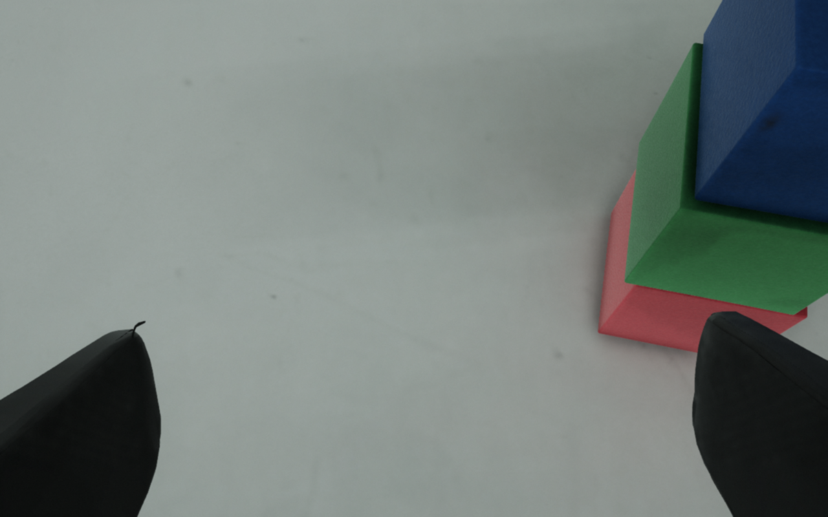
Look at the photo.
Measured sideways from the fingers, the position of pixel (13, 234) is 15.2 cm to the left.
In the gripper's forward direction, the gap from the tips to the green cube at pixel (781, 282) measures 7.4 cm.
The side of the gripper that the green cube at pixel (781, 282) is on is the right.
Counting only the direction the gripper points, pixel (477, 441) is ahead of the jaw tips by 9.8 cm.
The side of the gripper that pixel (640, 411) is on is the right.
